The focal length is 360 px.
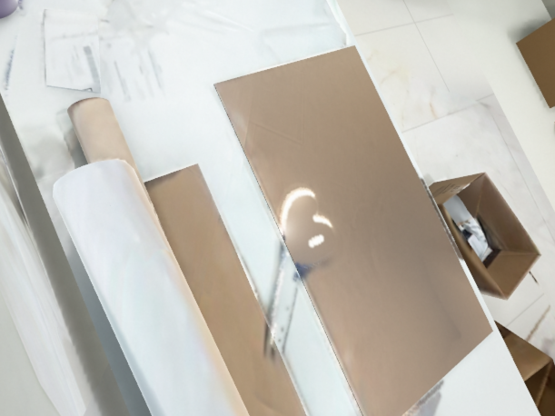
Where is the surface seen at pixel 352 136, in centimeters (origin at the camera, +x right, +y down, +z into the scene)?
(12.6, -12.0, 59.4)

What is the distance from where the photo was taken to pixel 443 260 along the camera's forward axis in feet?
1.99

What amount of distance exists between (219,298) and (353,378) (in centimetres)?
22.3

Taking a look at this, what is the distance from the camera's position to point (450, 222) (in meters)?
1.51

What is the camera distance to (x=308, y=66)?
0.59 meters

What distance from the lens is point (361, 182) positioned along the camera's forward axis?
58.2 cm

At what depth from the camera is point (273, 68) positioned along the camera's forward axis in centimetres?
56.9

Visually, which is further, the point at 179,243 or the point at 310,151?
the point at 310,151

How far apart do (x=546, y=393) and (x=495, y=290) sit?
1.443 feet

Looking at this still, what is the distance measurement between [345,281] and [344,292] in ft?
0.06

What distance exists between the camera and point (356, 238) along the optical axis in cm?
55.8

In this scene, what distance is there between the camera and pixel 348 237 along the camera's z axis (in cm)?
55.3

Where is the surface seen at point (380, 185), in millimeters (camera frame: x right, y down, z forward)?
(171, -38, 593)

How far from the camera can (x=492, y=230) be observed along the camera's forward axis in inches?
68.57

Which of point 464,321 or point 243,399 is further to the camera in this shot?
point 464,321

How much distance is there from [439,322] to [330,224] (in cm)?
24.1

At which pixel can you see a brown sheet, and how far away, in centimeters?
[329,139], 57.7 centimeters
